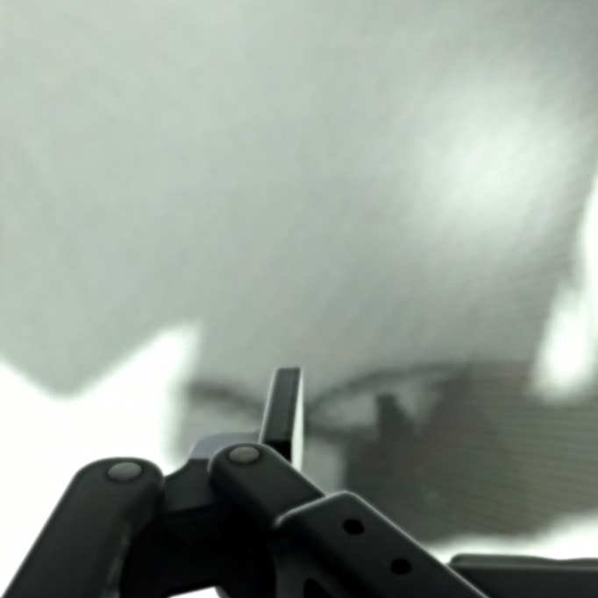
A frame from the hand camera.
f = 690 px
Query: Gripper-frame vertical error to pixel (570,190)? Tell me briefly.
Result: You'd move 3.9 centimetres up.
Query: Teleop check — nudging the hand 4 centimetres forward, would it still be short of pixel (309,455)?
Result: Yes
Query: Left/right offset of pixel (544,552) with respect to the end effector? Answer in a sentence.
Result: The lateral move that lines the hand up with pixel (544,552) is 5.1 centimetres right.
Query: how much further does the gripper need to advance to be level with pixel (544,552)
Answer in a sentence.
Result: The fingertips would come level with pixel (544,552) after a forward move of 8.1 centimetres.
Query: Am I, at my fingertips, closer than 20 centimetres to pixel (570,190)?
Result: Yes
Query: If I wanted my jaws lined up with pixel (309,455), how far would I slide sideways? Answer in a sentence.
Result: The lateral move that lines the hand up with pixel (309,455) is 4.5 centimetres left.
